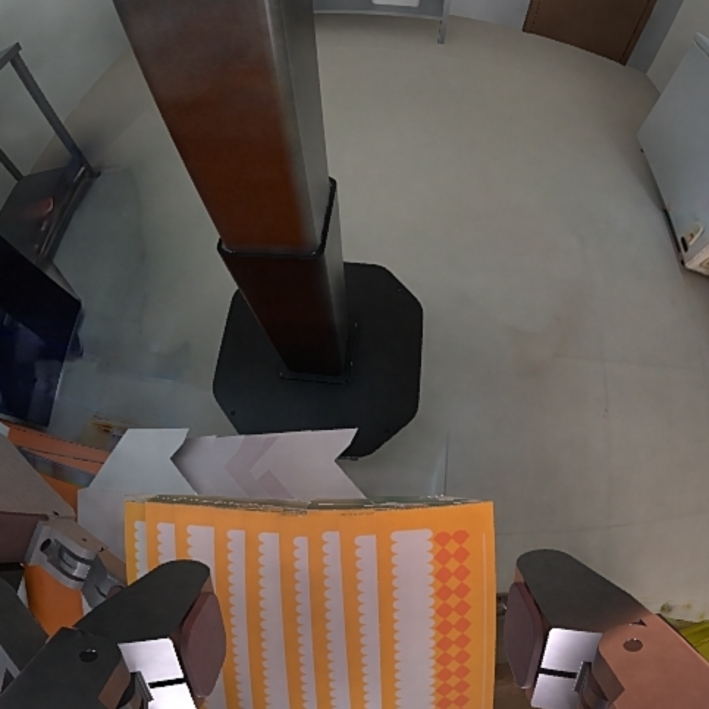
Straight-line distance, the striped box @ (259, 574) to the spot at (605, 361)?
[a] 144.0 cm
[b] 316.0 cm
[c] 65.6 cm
a
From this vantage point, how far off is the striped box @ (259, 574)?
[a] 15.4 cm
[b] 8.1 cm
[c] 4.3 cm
a
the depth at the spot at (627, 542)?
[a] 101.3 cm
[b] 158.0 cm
a
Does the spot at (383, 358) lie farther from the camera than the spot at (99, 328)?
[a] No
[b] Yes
a
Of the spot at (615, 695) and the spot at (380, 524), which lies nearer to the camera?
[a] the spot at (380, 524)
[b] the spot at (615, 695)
b
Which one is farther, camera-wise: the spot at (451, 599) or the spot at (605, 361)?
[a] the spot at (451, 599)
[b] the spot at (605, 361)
b
